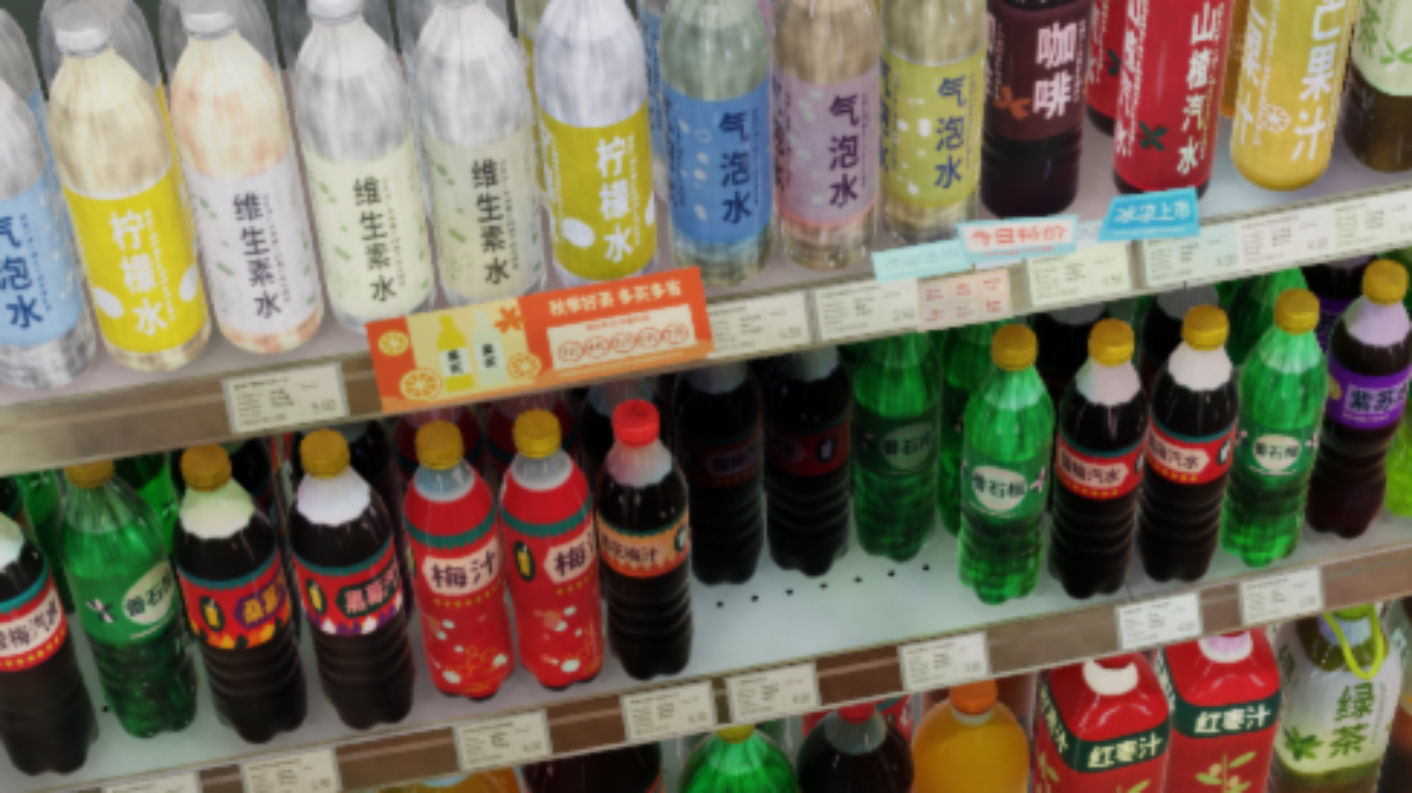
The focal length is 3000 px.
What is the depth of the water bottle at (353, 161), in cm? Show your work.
True span: about 6.1 cm
Edge pixels: (307, 169), (416, 151)
Span in pixels = sqrt((416 - 307)^2 + (169 - 151)^2) = 110 px
Distance = focal length * true span / span in pixels = 3000 * 6.1 / 110 = 166.4 cm
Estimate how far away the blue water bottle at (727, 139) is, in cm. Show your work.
True span: about 6.1 cm
Edge pixels: (665, 141), (771, 138)
Span in pixels = sqrt((771 - 665)^2 + (141 - 138)^2) = 106 px
Distance = focal length * true span / span in pixels = 3000 * 6.1 / 106 = 172.6 cm
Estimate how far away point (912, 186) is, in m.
1.775
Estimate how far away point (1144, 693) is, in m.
2.259
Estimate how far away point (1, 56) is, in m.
1.637
